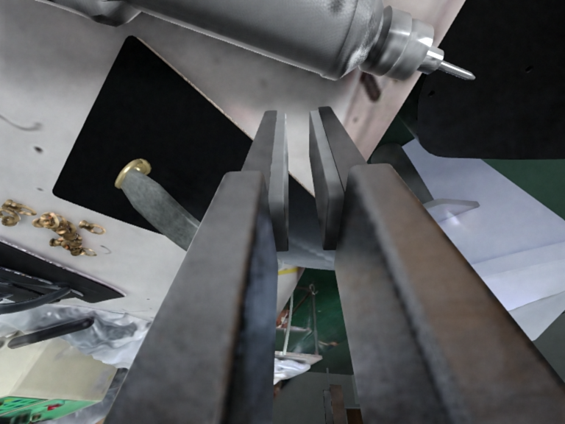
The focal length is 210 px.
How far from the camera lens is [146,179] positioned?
11.6 centimetres

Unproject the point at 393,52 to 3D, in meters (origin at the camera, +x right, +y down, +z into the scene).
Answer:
(0.045, -0.065, 0.087)

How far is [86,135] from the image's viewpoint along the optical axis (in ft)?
0.411

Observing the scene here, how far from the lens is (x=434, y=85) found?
42.1 centimetres

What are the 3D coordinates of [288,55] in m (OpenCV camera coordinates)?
(0.002, -0.066, 0.090)

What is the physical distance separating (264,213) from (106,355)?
689 millimetres

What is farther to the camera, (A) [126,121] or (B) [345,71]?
(A) [126,121]

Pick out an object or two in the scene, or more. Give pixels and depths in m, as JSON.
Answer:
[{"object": "black panel", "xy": [18, 261], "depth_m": 0.293}, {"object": "translucent flat plate", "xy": [446, 209], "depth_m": 0.588}, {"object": "brass fitting", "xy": [8, 220], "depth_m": 0.219}, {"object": "gold ring fitting", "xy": [143, 166], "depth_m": 0.130}]

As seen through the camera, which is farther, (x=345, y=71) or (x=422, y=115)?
(x=422, y=115)

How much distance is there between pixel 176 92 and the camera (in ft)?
0.387

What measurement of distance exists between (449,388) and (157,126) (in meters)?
0.154

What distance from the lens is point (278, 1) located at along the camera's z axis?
74 mm

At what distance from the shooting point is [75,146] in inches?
5.00

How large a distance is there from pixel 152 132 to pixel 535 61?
2.092 ft

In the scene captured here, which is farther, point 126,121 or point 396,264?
point 126,121

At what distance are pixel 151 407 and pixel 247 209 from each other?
2.0cm

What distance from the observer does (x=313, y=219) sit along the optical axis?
15.8cm

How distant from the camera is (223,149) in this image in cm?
13.1
